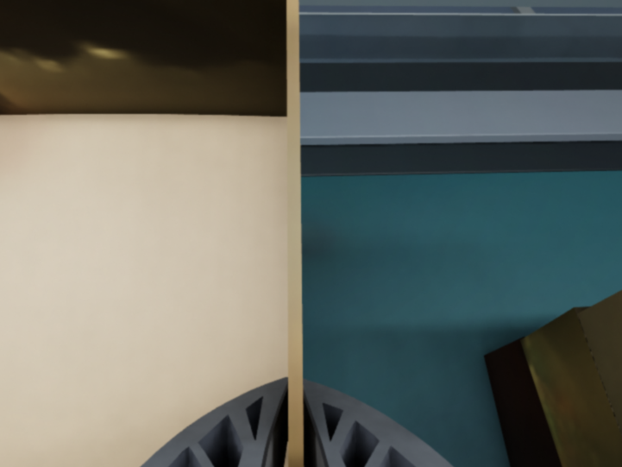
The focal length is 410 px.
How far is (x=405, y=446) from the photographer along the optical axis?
7.5 cm

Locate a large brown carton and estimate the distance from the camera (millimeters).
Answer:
[505, 382], 391 millimeters

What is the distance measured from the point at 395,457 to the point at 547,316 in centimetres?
45.4

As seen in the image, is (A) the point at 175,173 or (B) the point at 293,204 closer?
(B) the point at 293,204

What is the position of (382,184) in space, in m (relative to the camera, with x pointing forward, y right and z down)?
(0.525, 0.090, -0.063)

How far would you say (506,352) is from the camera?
387 mm

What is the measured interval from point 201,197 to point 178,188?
0.034 feet

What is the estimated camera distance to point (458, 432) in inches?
15.59

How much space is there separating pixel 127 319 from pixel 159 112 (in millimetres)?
85

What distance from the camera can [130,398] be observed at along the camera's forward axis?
0.493ft

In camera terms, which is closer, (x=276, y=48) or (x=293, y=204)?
(x=293, y=204)

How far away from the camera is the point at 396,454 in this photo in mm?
74

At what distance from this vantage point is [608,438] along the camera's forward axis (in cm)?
26.6

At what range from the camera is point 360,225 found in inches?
19.51

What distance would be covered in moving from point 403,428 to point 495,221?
1.566ft

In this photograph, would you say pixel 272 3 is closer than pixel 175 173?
Yes

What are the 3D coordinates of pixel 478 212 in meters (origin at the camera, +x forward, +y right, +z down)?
(0.513, 0.206, -0.026)

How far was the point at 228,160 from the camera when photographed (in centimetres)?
17.1
